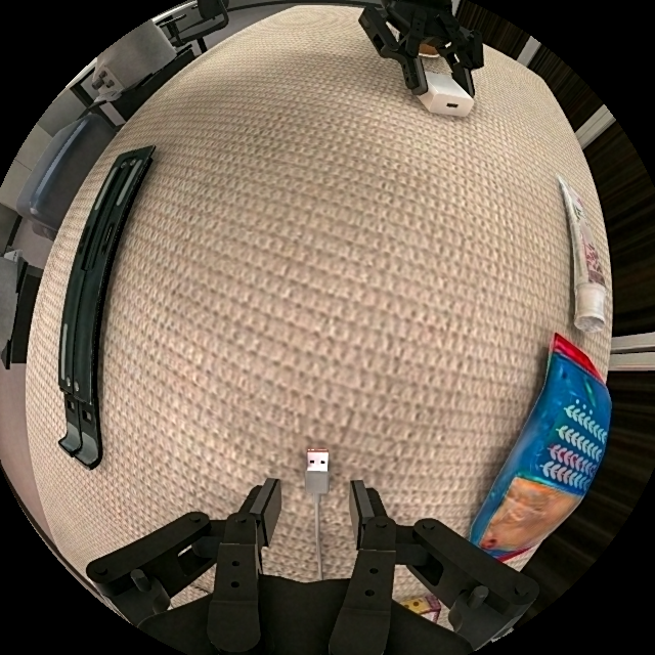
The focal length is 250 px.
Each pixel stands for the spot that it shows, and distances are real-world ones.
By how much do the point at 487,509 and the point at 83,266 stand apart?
36.0cm

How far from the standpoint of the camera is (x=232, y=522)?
0.231 ft

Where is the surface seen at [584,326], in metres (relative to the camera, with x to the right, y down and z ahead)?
(0.212, 0.000, 0.122)

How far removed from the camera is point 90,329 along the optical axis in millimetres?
123

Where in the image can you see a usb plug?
(318, 460)

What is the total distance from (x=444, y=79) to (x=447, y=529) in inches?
13.28

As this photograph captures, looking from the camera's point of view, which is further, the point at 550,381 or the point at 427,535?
the point at 550,381

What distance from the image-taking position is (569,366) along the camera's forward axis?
10.7cm

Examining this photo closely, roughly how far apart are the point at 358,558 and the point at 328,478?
2.80 inches

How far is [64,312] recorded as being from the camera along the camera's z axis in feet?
0.408

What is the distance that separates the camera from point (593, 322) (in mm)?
111

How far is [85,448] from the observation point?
11.8 cm

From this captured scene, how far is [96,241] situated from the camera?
13.2 centimetres

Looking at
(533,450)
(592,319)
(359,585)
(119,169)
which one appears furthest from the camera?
(119,169)

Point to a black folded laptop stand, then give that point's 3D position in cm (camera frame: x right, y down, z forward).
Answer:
[96,248], at (-19.1, -6.6, 13.1)

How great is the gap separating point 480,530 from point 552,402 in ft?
0.321

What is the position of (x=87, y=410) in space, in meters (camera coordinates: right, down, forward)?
(-0.198, 0.069, 0.124)

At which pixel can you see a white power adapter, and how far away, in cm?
(443,88), 12.9 cm

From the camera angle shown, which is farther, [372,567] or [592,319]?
[592,319]

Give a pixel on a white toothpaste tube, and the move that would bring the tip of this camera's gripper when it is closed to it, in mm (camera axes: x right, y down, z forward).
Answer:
(585, 251), offset (230, -159, 8)

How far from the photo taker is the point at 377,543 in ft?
0.202
